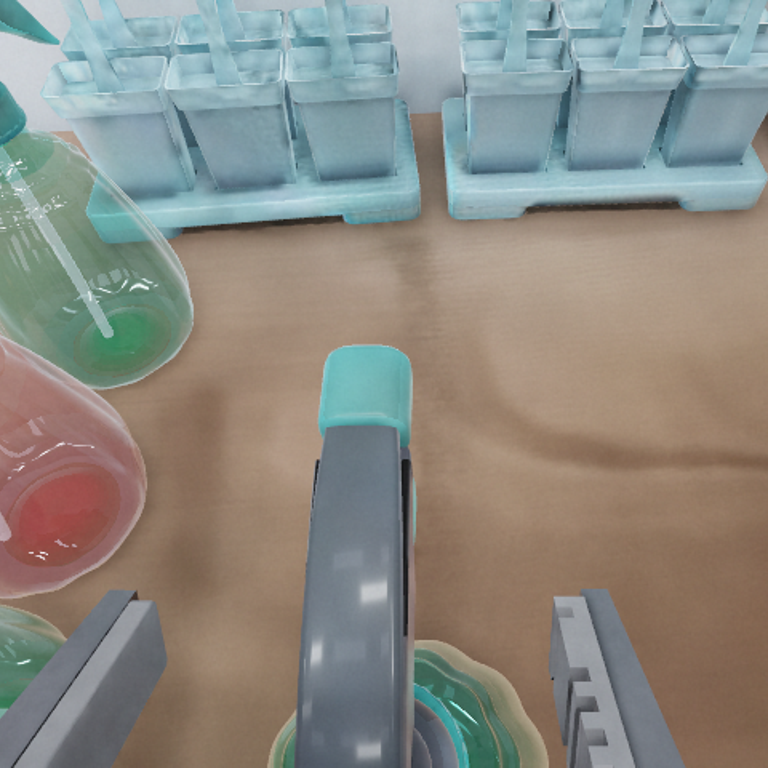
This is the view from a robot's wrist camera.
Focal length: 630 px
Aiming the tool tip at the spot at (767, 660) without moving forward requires 139 mm right and 132 mm down.
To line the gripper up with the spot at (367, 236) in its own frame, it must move 9 mm up.
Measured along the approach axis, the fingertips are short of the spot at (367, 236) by 335 mm.
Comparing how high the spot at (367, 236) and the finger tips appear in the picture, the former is higher.
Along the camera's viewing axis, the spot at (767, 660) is 253 mm out.
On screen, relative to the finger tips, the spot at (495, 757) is lower.
